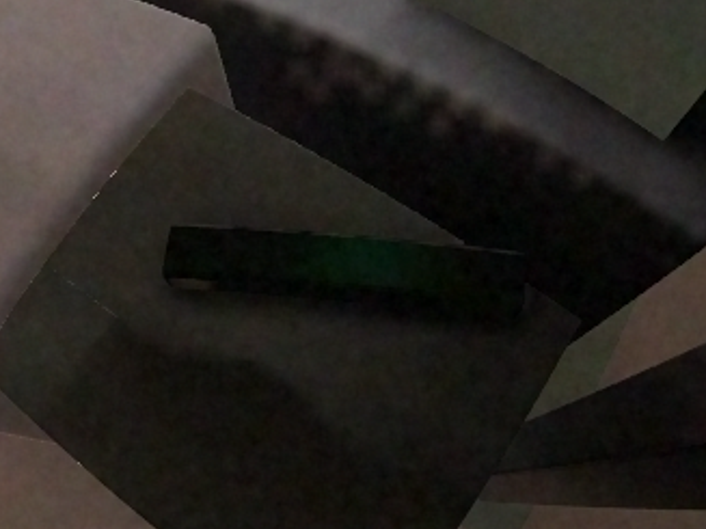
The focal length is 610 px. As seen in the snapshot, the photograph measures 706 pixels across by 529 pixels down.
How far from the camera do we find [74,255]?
0.667ft

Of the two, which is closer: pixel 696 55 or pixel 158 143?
pixel 696 55

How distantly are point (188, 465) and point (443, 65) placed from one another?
0.18m

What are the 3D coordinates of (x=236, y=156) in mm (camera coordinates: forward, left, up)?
(217, 41, 39)

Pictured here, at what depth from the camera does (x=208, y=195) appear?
0.693 feet

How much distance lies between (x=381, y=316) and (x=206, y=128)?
0.10m

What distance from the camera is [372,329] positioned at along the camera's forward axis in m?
0.19

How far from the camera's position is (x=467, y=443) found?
7.15 inches

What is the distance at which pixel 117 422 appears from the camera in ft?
0.60

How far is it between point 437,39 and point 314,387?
15.0 centimetres

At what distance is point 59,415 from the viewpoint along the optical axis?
183 millimetres

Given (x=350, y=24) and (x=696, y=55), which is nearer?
(x=696, y=55)

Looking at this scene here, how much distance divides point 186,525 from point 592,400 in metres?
0.23

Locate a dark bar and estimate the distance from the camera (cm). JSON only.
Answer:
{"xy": [247, 255], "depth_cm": 18.8}

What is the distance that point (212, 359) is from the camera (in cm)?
19.0

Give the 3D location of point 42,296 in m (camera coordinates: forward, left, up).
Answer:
(0.198, 0.109, -0.009)

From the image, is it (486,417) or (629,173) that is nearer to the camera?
(486,417)

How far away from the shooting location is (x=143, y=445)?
0.18m
